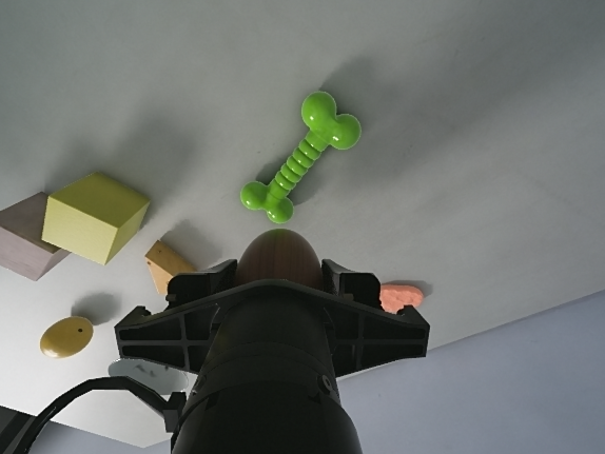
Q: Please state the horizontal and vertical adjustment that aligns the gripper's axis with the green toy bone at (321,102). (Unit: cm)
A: Right by 4cm, up by 14cm
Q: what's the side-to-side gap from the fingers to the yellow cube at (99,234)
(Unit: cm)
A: Left by 17cm
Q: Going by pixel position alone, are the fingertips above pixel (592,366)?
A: Yep
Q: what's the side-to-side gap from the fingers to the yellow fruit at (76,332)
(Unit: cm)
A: Left by 31cm
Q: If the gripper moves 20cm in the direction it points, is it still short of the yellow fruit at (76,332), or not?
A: Nope
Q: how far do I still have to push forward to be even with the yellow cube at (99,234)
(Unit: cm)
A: Approx. 2cm
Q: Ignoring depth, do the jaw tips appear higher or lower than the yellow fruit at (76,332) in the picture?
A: Higher
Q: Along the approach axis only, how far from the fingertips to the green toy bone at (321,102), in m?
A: Approx. 0.01m
